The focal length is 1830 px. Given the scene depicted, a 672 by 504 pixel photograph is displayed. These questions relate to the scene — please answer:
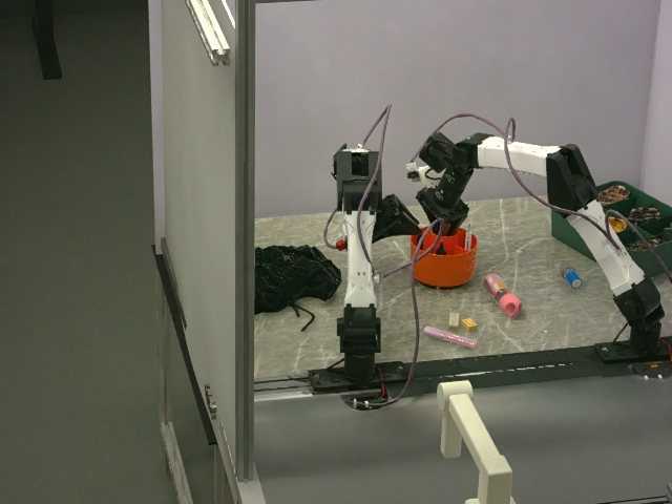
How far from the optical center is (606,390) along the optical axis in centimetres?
370.6

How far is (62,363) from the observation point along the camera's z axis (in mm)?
5188

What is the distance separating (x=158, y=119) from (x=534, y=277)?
3.060ft

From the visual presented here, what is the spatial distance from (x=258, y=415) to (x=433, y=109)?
1.058 meters

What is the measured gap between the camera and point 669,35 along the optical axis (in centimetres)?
429.9

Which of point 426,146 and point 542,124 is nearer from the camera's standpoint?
point 426,146

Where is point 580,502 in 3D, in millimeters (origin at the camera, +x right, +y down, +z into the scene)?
(449, 461, 3366)

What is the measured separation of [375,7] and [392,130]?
312 mm

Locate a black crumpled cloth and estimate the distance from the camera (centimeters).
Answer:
(297, 272), 398.7 centimeters

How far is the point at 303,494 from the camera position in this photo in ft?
11.045

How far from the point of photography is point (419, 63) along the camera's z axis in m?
4.267

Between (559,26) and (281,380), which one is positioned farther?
(559,26)

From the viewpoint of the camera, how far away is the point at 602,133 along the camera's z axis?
4456 mm

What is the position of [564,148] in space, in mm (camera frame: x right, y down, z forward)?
(474, -215, 3792)

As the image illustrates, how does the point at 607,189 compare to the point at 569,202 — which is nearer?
the point at 569,202

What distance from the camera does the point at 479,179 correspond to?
4.438 metres

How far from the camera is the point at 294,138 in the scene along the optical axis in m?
4.284

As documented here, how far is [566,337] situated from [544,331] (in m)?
0.051
